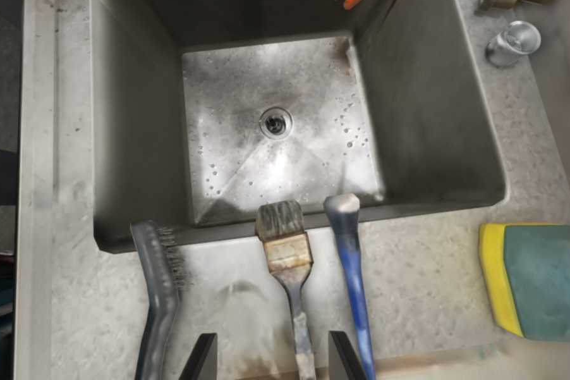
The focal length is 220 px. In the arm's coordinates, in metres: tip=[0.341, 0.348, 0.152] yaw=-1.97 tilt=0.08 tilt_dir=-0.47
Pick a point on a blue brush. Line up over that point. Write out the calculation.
Blue brush: at (335, 207)
Spot straight below the gripper: (273, 264)
Error right in the picture ≈ 0.066 m
Error up in the picture ≈ 0.062 m
Picture right, in the arm's axes = (cos(yaw), sin(yaw)) = (cos(-1.97), sin(-1.97)) = (-0.389, -0.921)
Picture up, in the arm's axes = (-sin(yaw), cos(yaw)) = (0.921, -0.389)
Move = error right × picture right + error up × picture up = 0.066 × (-0.389, -0.921) + 0.062 × (0.921, -0.389) = (0.031, -0.085) m
New position = tip + move = (0.341, 0.348) + (0.031, -0.085) = (0.372, 0.263) m
Length of the move = √(0.031² + (-0.085)²) = 0.090 m
Lined up to begin with (within 0.02 m)? 0.090 ≥ 0.02, so no
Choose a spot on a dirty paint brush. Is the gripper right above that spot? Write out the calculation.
Dirty paint brush: at (289, 245)
Spot straight below the gripper: (273, 264)
Error right in the picture ≈ 0.017 m
Error up in the picture ≈ 0.020 m
Picture right, in the arm's axes = (cos(yaw), sin(yaw)) = (cos(-1.97), sin(-1.97)) = (-0.389, -0.921)
Picture up, in the arm's axes = (-sin(yaw), cos(yaw)) = (0.921, -0.389)
Move = error right × picture right + error up × picture up = 0.017 × (-0.389, -0.921) + 0.020 × (0.921, -0.389) = (0.012, -0.023) m
New position = tip + move = (0.341, 0.348) + (0.012, -0.023) = (0.353, 0.325) m
Length of the move = √(0.012² + (-0.023)²) = 0.026 m
Lined up (within 0.02 m)? 0.026 ≥ 0.02, so no
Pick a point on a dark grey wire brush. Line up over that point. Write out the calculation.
Dark grey wire brush: at (164, 296)
Spot straight below the gripper: (273, 264)
Error right in the picture ≈ -0.115 m
Error up in the picture ≈ -0.032 m
Picture right, in the arm's axes = (cos(yaw), sin(yaw)) = (cos(-1.97), sin(-1.97)) = (-0.389, -0.921)
Picture up, in the arm's axes = (-sin(yaw), cos(yaw)) = (0.921, -0.389)
Move = error right × picture right + error up × picture up = -0.115 × (-0.389, -0.921) + (-0.032) × (0.921, -0.389) = (0.015, 0.118) m
New position = tip + move = (0.341, 0.348) + (0.015, 0.118) = (0.356, 0.466) m
Length of the move = √(0.015² + 0.118²) = 0.119 m
Lined up to begin with (within 0.02 m)? 0.119 ≥ 0.02, so no
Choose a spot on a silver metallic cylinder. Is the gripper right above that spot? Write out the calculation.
Silver metallic cylinder: at (501, 48)
Spot straight below the gripper: (273, 264)
Error right in the picture ≈ 0.279 m
Error up in the picture ≈ 0.253 m
Picture right, in the arm's axes = (cos(yaw), sin(yaw)) = (cos(-1.97), sin(-1.97)) = (-0.389, -0.921)
Picture up, in the arm's axes = (-sin(yaw), cos(yaw)) = (0.921, -0.389)
Move = error right × picture right + error up × picture up = 0.279 × (-0.389, -0.921) + 0.253 × (0.921, -0.389) = (0.124, -0.355) m
New position = tip + move = (0.341, 0.348) + (0.124, -0.355) = (0.465, -0.007) m
Length of the move = √(0.124² + (-0.355)²) = 0.376 m
Lined up (within 0.02 m)? 0.376 ≥ 0.02, so no
